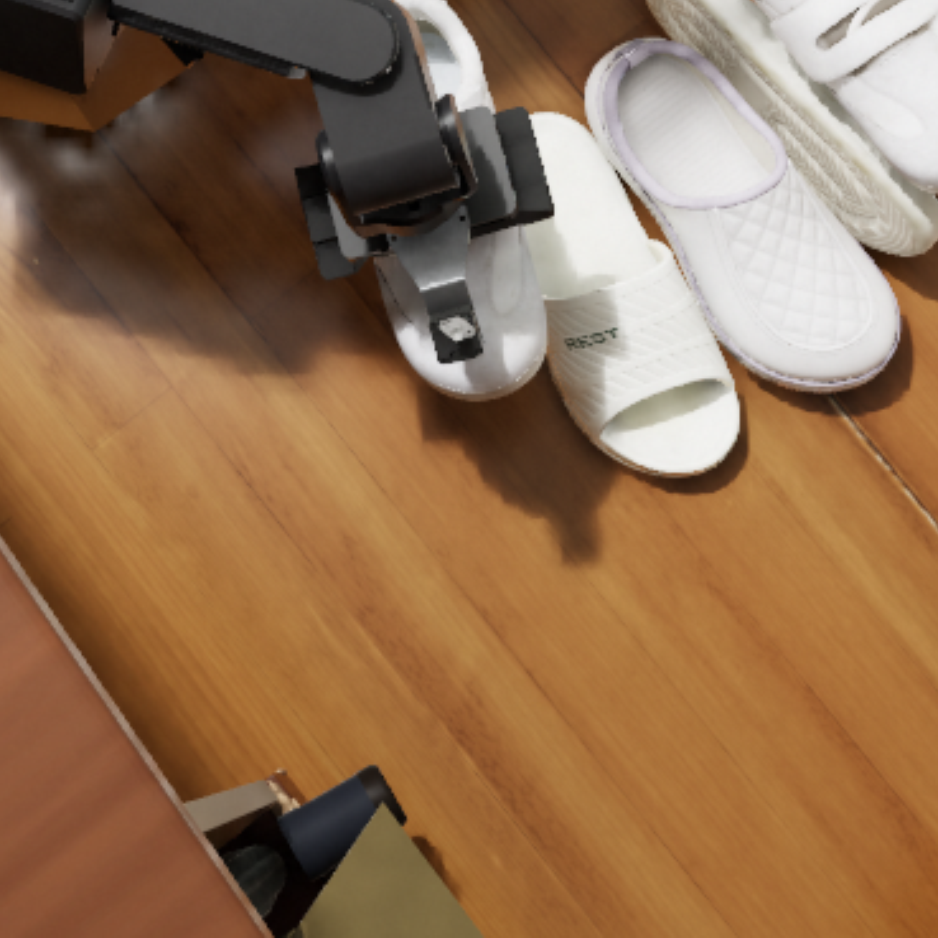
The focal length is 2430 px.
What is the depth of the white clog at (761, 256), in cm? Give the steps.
Physical size: about 26.6 cm
Edge pixels: (607, 55), (859, 383)
Size in pixels = sqrt((859 - 607)^2 + (383 - 55)^2) = 414 px
Distance = focal length * physical size / size in pixels = 2430 * 26.6 / 414 = 156.1 cm
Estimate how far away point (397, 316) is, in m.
1.441
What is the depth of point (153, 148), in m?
1.620
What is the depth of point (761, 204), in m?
1.502
